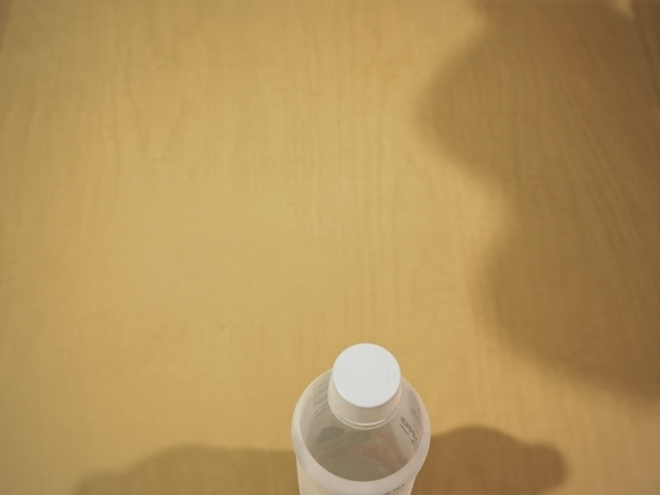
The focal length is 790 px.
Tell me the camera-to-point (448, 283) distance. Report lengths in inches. 23.6 inches
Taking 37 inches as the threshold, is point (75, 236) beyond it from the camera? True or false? false
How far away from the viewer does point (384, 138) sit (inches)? 26.6 inches
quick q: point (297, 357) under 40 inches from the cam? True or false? true
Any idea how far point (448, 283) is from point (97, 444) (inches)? 10.8 inches
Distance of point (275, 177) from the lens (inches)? 25.7 inches
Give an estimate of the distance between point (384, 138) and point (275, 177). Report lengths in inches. 3.9 inches
